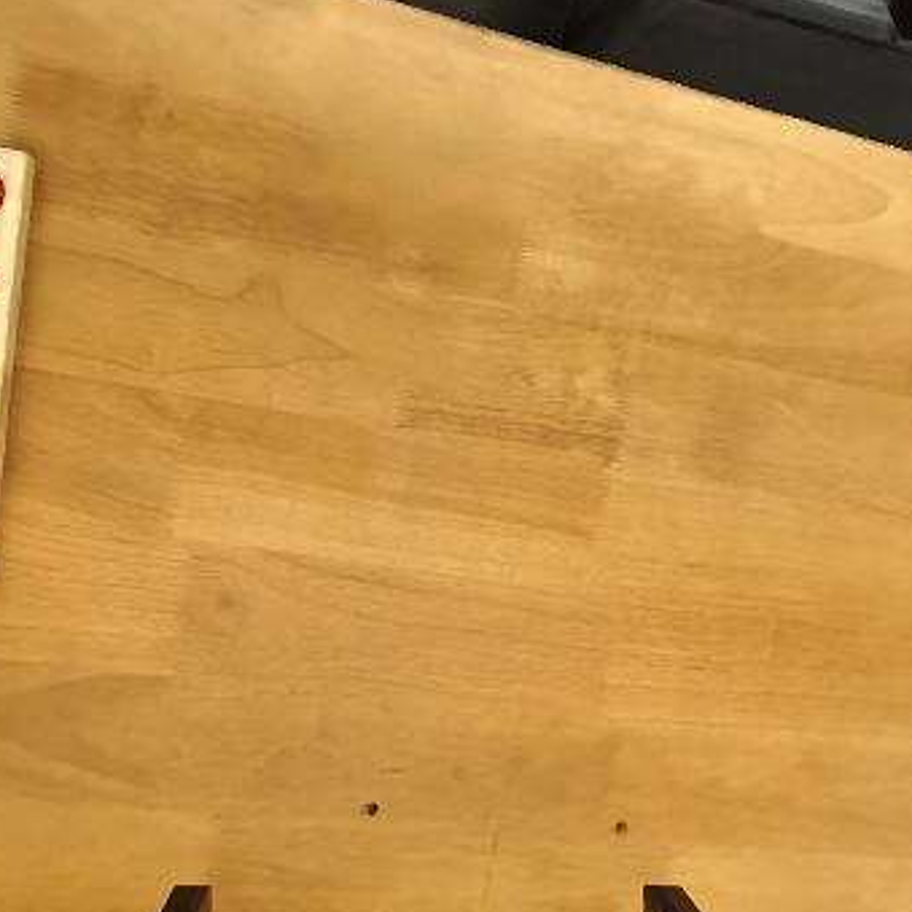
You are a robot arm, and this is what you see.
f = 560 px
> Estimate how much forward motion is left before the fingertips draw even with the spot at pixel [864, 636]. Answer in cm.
24.7 cm.
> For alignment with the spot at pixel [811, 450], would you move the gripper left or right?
Right.
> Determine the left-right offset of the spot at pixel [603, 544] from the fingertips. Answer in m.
Right: 0.120 m.
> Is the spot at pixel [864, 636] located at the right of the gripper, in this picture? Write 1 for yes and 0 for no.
1
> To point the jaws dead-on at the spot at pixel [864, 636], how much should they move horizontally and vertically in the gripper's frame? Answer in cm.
Right: 30.2 cm / down: 1.6 cm.
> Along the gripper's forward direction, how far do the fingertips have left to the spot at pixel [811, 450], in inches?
8.6 in.
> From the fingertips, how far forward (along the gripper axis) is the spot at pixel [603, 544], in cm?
21.0 cm.
